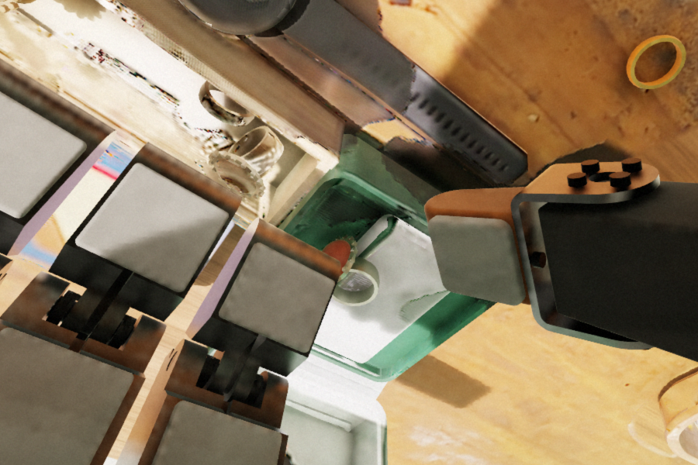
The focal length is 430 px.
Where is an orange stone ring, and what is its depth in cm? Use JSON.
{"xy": [334, 249], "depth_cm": 16.5}
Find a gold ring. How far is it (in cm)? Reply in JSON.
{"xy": [630, 73], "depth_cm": 17.2}
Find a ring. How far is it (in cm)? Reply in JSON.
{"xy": [262, 142], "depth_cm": 16.6}
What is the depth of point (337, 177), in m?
0.16
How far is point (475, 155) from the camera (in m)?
0.19
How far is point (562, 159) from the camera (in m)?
0.20
